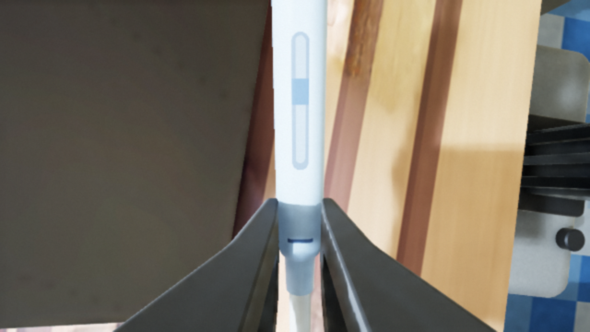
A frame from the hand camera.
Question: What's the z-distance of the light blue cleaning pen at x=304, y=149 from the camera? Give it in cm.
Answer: ~10.9 cm

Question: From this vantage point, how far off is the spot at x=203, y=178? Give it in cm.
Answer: ~17.7 cm

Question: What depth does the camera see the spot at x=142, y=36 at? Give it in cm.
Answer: ~16.1 cm

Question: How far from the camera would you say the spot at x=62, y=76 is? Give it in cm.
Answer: ~14.6 cm

